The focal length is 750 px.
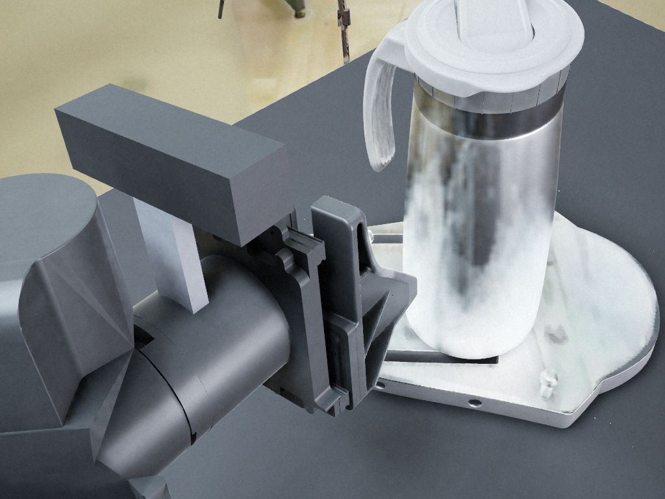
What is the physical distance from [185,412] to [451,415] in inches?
11.26

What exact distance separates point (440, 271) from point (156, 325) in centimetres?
22.4

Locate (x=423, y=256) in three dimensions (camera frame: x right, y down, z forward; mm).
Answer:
(56, 5, 461)

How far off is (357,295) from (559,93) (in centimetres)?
15.5

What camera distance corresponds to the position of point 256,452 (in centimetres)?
51.2

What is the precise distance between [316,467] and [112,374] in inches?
11.66

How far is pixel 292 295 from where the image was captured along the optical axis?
0.950 ft

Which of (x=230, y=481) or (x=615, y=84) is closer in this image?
(x=230, y=481)

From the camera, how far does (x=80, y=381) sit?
22.6cm

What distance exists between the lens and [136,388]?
0.852 feet

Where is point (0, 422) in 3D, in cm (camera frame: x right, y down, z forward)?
(-9.2, 4.8, 20.9)

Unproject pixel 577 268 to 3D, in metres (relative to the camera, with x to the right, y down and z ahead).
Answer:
(0.183, 0.014, 0.562)

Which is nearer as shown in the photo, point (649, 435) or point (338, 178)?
point (649, 435)

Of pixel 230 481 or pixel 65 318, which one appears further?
pixel 230 481

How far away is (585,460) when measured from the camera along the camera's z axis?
48.7cm

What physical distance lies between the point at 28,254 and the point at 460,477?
1.178 ft

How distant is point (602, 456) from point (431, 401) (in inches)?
4.57

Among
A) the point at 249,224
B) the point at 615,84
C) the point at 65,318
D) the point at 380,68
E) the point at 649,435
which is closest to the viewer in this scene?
the point at 65,318

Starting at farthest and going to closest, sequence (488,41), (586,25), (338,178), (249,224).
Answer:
(586,25) > (338,178) > (488,41) > (249,224)

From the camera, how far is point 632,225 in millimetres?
610

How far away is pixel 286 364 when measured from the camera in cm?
32.0

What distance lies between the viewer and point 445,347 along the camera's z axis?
51.5cm

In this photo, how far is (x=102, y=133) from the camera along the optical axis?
0.839ft
